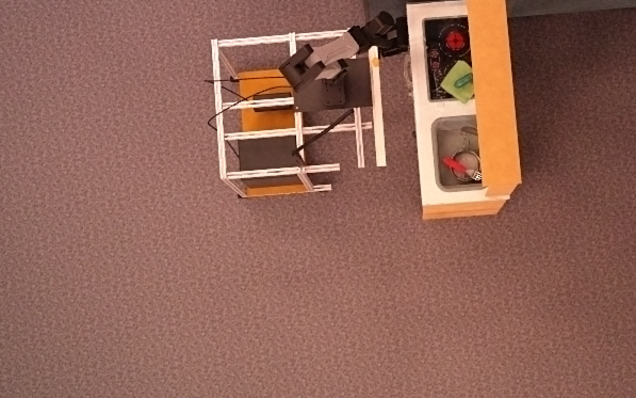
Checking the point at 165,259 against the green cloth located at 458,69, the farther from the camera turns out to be the point at 165,259.
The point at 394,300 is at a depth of 4.91 m.
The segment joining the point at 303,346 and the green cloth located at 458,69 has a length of 1.24 m.
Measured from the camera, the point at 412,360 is 4.88 m away.
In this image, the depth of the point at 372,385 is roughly 4.88 m.
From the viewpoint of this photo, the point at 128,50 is 5.07 m away.
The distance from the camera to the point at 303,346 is 4.91 m.
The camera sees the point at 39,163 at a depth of 5.05 m.
